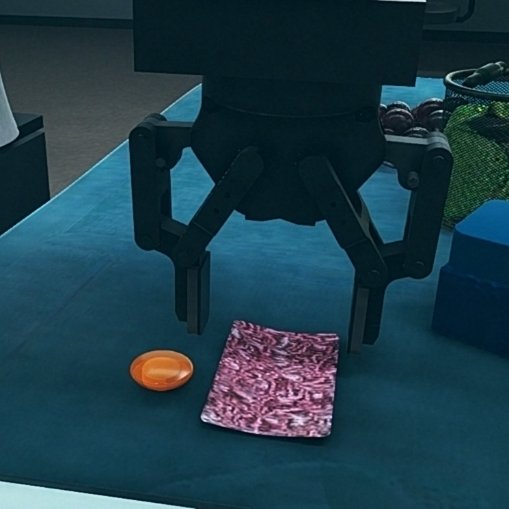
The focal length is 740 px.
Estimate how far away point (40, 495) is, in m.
0.28
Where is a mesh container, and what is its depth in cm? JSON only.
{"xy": [475, 93], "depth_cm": 47.1}
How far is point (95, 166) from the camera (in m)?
0.65
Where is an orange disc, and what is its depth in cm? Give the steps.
Pixel: (163, 364)
Edges: (129, 370), (193, 370)
Size in pixels = 193 - 129 = 64 px
Real size ≈ 3.0 cm
Distance from the camera = focal length * real size / size in pixels = 740 * 3.0 / 64 = 34.7 cm
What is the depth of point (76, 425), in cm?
32.5
